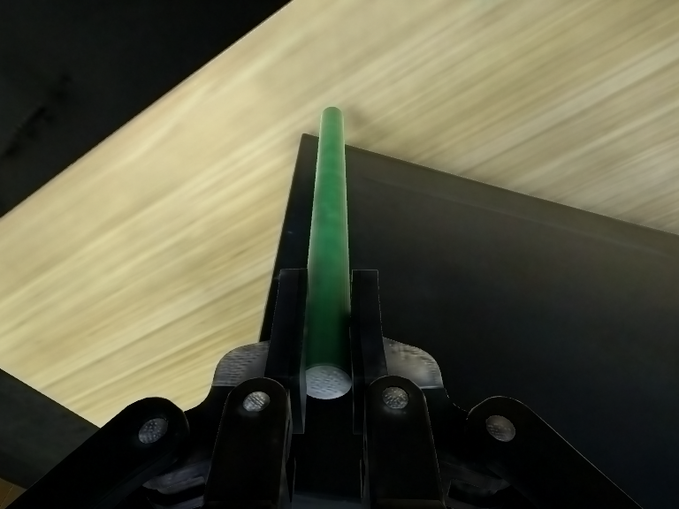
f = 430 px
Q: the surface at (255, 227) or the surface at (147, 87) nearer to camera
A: The surface at (255, 227).
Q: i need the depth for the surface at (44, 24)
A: 0.869 m.
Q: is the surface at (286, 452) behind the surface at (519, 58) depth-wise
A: No.
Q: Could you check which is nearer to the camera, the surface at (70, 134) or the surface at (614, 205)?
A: The surface at (614, 205).
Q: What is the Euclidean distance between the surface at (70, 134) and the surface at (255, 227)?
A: 0.887 m.
